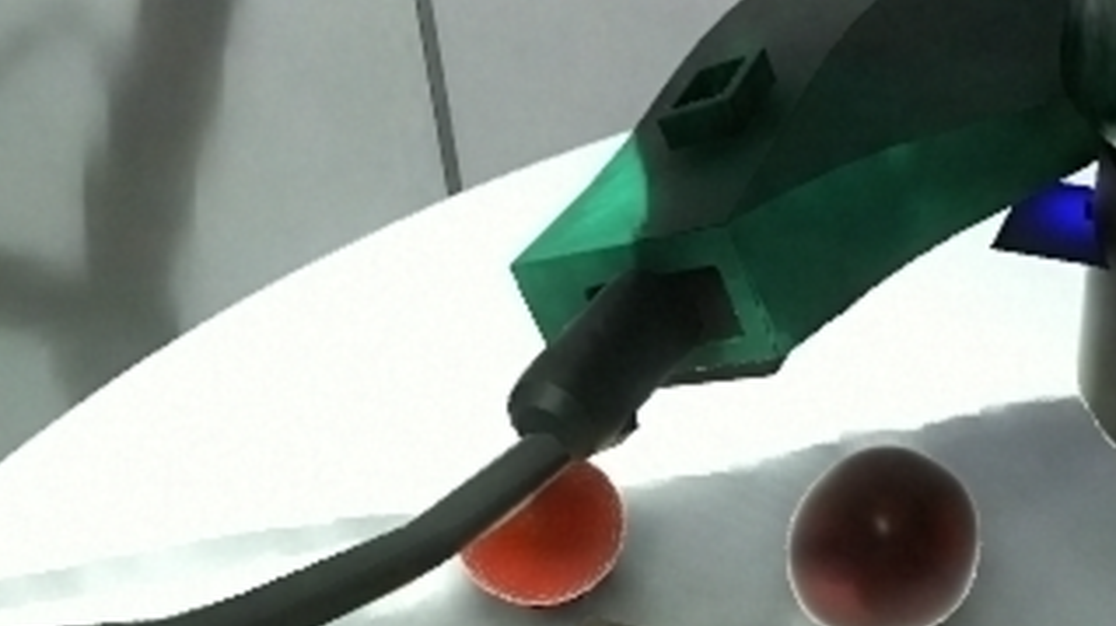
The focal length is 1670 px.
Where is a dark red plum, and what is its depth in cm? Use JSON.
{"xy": [876, 554], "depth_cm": 41.5}
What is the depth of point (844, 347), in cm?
56.0
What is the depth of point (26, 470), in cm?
52.9
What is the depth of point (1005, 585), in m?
0.460
